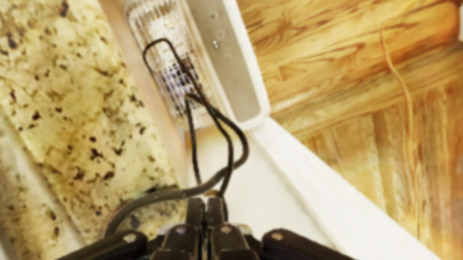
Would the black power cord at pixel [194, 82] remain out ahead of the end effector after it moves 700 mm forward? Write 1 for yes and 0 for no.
0
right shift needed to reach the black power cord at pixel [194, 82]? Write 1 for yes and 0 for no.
0
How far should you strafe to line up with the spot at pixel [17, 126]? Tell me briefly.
Roughly 134 mm left for the spot at pixel [17, 126].
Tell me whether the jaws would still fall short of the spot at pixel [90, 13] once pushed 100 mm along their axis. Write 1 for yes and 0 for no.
0
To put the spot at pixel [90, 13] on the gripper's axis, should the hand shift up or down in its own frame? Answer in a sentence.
For pointing at the spot at pixel [90, 13], the required vertical shift in gripper coordinates is up.
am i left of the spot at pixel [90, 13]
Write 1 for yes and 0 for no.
0
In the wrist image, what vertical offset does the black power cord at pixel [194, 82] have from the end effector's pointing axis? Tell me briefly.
Roughly 74 mm up.
